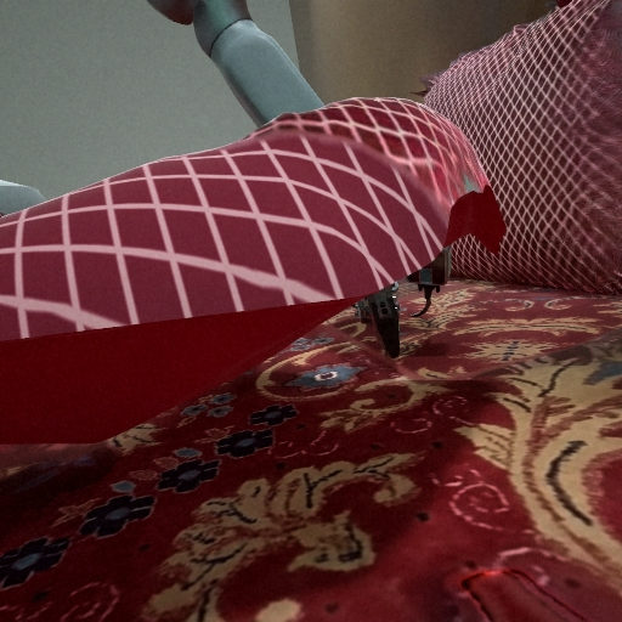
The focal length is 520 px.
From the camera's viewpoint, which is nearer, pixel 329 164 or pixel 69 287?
pixel 69 287

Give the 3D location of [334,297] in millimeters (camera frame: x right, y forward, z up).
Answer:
(10, 213, 6)

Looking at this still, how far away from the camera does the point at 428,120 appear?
0.304 metres

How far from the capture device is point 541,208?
678 mm

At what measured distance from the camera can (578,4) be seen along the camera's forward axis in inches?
25.89

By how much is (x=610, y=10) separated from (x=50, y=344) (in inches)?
27.15

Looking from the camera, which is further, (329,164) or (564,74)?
(564,74)

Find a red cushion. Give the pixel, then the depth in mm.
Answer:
[280,254], 219 mm

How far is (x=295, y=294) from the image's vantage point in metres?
0.212

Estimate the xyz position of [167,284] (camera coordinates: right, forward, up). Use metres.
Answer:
(-0.057, 0.209, 0.010)

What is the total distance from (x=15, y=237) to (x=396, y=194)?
17.7 centimetres

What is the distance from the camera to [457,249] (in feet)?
2.813

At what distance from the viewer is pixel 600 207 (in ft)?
2.035

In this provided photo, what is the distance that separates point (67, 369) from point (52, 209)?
3.09 inches

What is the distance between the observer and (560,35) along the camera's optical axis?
0.656 m

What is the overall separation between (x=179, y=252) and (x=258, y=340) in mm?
72

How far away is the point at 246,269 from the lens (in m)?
0.214

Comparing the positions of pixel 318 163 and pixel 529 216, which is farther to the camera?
pixel 529 216
